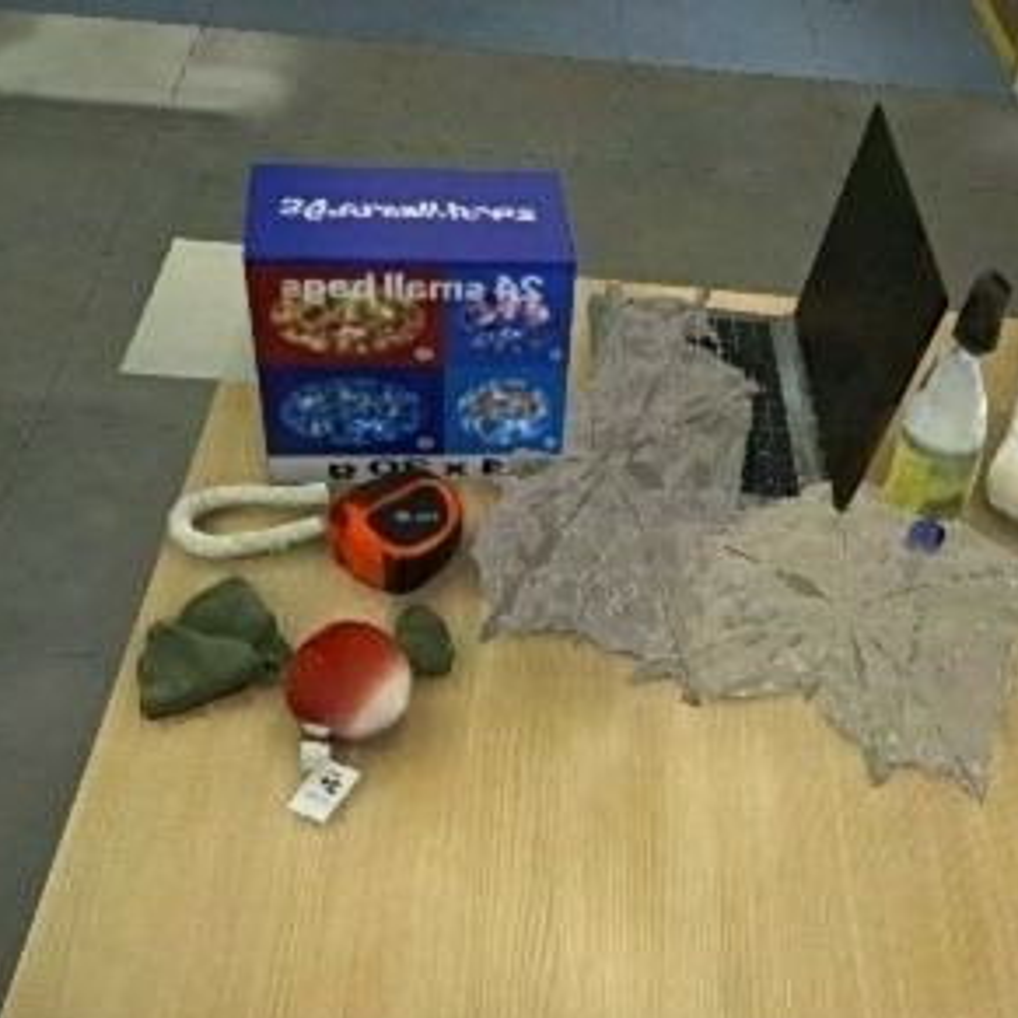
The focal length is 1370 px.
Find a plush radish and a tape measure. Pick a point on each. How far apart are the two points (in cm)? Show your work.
Plush radish: pixel (351, 680), depth ≈ 85.9 cm
Tape measure: pixel (379, 522), depth ≈ 98.7 cm
Offset in the image plane ≈ 10.9 cm
Depth offset = 98.7 - 85.9 = 12.8 cm
Total distance = √(offset in the image plane² + depth offset²) = √(10.9² + 12.8²) = 16.8 cm
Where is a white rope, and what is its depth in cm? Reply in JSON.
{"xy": [264, 498], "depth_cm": 103.0}
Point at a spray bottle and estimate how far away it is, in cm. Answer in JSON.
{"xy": [946, 474], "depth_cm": 104.6}
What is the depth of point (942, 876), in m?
0.876
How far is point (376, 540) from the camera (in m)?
0.974
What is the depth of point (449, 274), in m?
0.948
